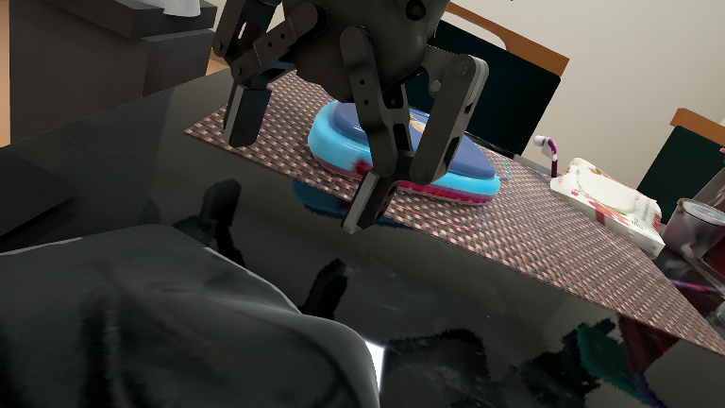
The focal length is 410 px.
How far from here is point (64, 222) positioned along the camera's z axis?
16.9cm

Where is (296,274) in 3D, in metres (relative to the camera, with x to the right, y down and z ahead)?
(-0.032, 0.034, 0.199)

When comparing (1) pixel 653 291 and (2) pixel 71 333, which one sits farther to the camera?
(1) pixel 653 291

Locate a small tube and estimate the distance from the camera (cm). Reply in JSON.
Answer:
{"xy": [549, 142], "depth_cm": 53.6}

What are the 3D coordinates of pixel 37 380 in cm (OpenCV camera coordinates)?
(-6.1, 3.3, 7.6)

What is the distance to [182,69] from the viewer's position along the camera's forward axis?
478 mm

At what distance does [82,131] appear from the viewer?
0.743 feet

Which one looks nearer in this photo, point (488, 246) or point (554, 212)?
point (488, 246)

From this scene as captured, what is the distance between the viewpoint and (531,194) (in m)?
0.465

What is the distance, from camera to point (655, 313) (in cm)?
32.7

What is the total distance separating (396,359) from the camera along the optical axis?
0.179m

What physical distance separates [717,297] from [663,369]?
0.805 feet

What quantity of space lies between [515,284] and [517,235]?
0.264 ft

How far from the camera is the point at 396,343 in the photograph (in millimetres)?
187

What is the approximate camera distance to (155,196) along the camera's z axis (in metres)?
0.205

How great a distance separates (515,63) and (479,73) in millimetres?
710

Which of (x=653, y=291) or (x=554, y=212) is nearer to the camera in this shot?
(x=653, y=291)

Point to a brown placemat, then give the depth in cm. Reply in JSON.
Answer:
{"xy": [526, 237], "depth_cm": 35.2}

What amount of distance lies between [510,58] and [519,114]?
11.1cm
